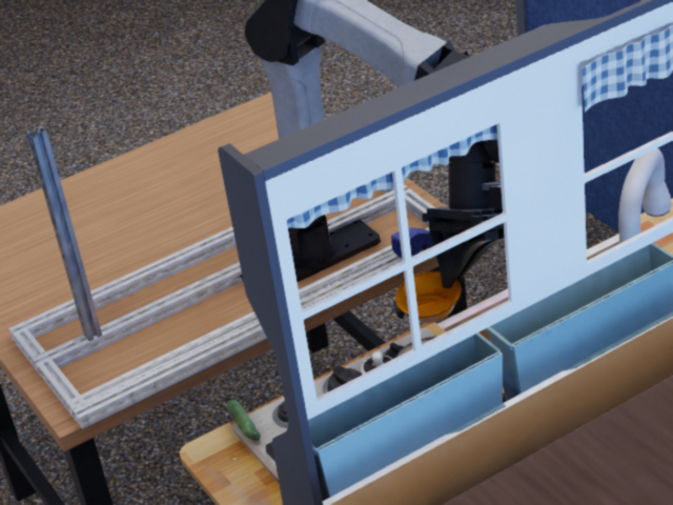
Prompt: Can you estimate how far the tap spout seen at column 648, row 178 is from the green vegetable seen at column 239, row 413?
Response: ~1.9 feet

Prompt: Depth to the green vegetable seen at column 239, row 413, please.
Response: ~6.1 feet

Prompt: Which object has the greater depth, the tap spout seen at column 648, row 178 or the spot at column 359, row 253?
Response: the spot at column 359, row 253

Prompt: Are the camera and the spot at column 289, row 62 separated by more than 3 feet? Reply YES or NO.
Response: YES

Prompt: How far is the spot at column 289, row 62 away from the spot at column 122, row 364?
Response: ~1.5 feet

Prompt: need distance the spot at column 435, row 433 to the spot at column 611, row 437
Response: ~0.7 feet

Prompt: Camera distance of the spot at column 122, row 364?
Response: ~6.6 feet

